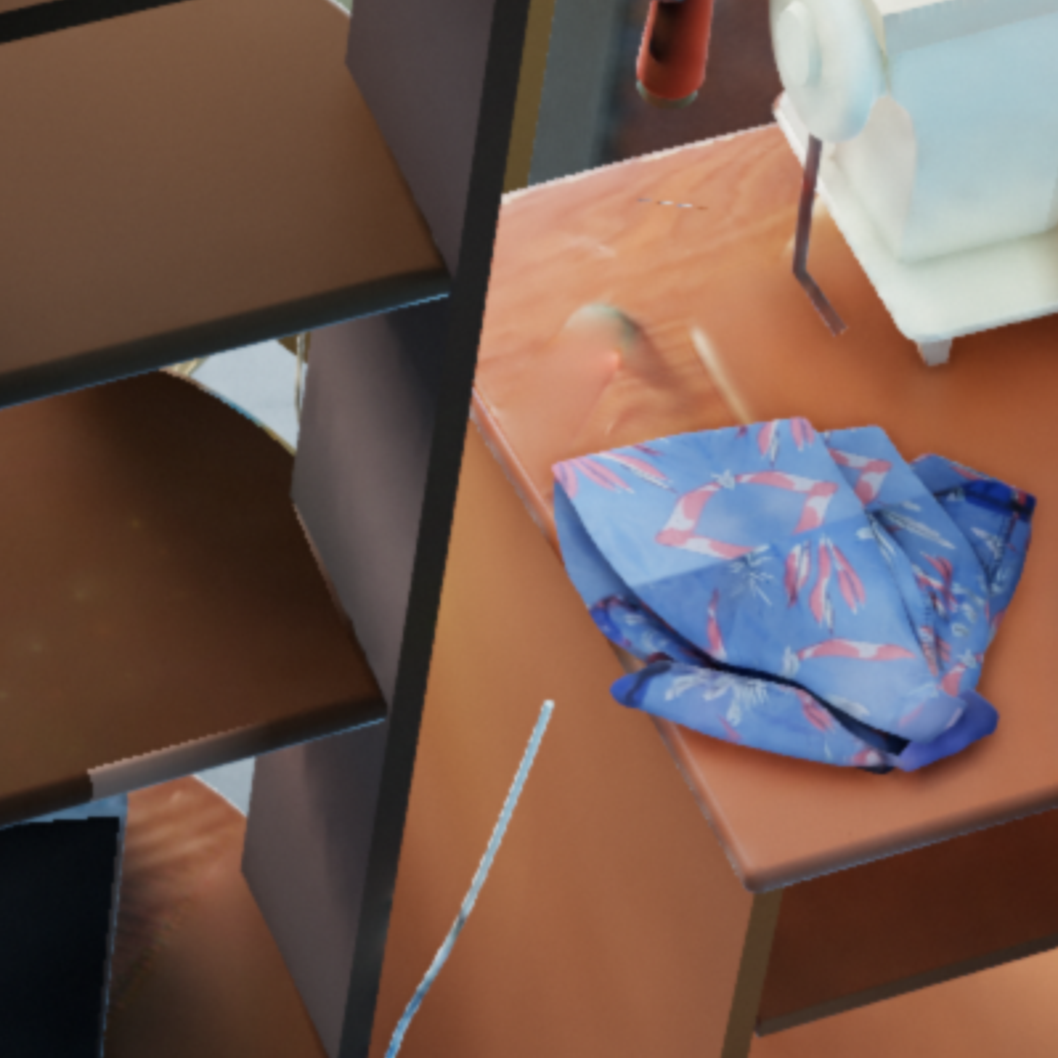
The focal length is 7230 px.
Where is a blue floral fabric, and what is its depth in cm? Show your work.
Location: (791, 526)
Endpoints: (560, 543), (1001, 623)
Apparent size = sqrt((1001 - 560)^2 + (623 - 543)^2) = 448 px
True size ≈ 22.7 cm
Distance = focal length * true size / apparent size = 7230 * 22.7 / 448 = 366.3 cm
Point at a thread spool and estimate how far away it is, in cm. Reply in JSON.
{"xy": [677, 80], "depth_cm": 375.5}
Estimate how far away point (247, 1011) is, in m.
3.529
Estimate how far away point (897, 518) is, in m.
3.703
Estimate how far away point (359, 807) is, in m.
3.384
